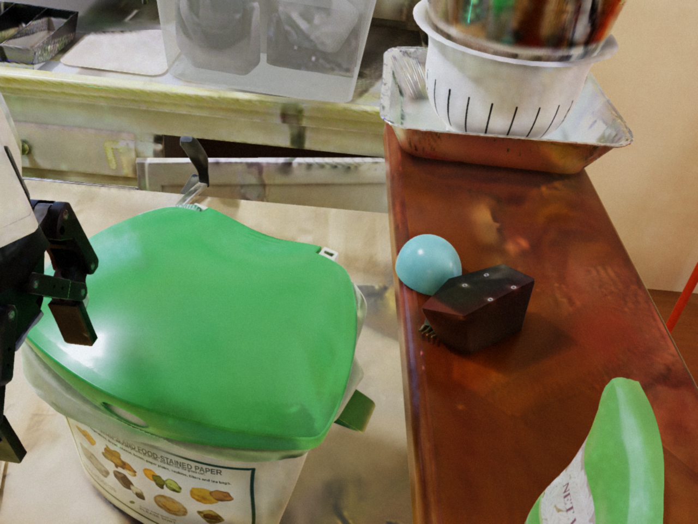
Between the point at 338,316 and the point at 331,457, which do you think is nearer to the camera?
the point at 338,316

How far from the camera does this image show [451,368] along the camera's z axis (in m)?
0.658

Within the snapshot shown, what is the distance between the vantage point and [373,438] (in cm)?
78.0

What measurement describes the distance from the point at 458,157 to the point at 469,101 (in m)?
0.082

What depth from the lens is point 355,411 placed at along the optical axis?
59.1 cm

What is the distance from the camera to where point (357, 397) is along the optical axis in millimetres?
589

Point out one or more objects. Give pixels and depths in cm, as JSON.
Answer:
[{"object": "light blue dome", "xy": [438, 266], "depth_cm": 72.6}, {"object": "pale rectangular mat", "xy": [112, 53], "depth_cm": 153.3}, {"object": "dark angular block", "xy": [464, 303], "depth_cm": 65.3}]

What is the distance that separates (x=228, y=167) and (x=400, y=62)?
1.625ft

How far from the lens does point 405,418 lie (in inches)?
25.49

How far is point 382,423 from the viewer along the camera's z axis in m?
0.798

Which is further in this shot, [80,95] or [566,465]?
[80,95]

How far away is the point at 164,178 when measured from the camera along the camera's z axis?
1433 mm

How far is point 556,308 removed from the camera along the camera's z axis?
2.436 ft

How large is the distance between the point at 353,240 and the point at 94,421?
1.839ft

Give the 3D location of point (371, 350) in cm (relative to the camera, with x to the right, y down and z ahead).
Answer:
(2.7, 10.8, 88.5)

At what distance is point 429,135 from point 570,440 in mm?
445

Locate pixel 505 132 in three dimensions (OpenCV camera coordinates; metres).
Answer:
(0.196, -0.163, 0.912)

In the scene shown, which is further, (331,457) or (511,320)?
(331,457)
